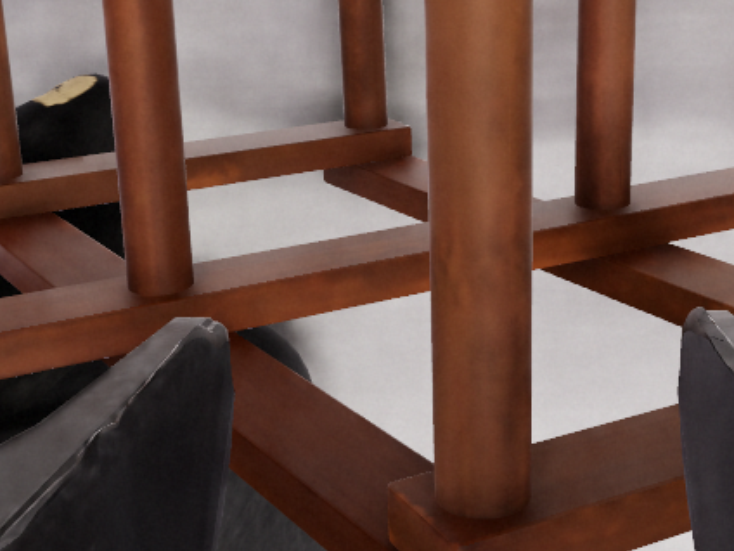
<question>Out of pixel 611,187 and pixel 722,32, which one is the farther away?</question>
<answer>pixel 722,32</answer>
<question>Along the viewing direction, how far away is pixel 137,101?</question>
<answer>241 millimetres</answer>
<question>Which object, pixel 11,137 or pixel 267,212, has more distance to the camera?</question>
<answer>pixel 267,212</answer>
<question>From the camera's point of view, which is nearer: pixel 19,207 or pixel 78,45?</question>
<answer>pixel 19,207</answer>
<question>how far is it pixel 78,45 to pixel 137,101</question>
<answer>188 millimetres</answer>
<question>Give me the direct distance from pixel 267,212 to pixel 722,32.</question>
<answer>148 millimetres</answer>
